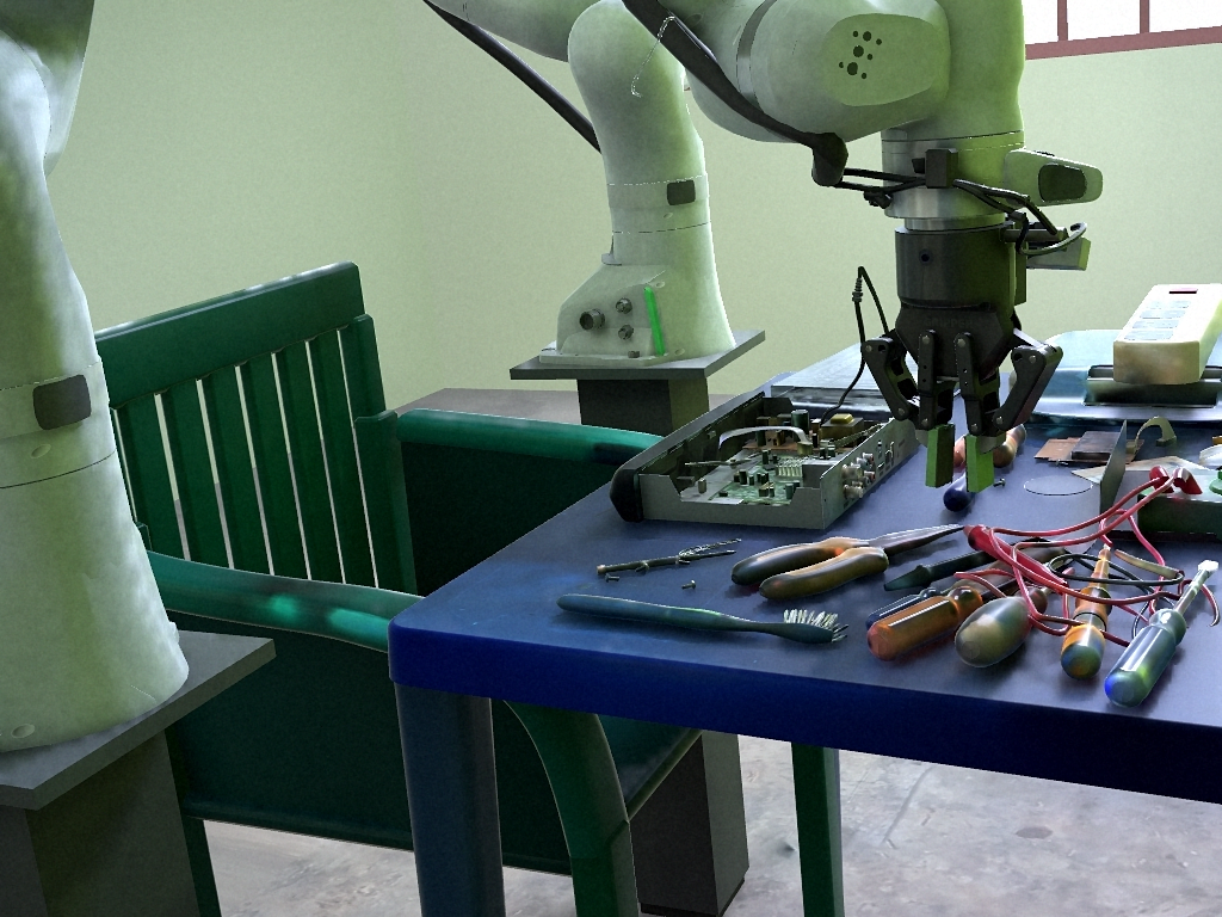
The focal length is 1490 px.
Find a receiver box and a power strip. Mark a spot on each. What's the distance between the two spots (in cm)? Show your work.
Receiver box: pixel (764, 442), depth ≈ 128.0 cm
Power strip: pixel (1171, 328), depth ≈ 122.1 cm
Difference in the image plane ≈ 34.1 cm
Depth difference = 128.0 − 122.1 = 5.9 cm
Distance = √(difference in the image plane² + depth difference²) = √(34.1² + 5.9²) = 34.6 cm
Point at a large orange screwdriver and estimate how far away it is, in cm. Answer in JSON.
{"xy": [893, 637], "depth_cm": 83.1}
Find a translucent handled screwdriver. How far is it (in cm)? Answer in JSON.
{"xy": [1147, 646], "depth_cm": 77.7}
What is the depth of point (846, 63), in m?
0.849
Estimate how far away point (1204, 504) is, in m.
0.958
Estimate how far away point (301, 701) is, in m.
1.272
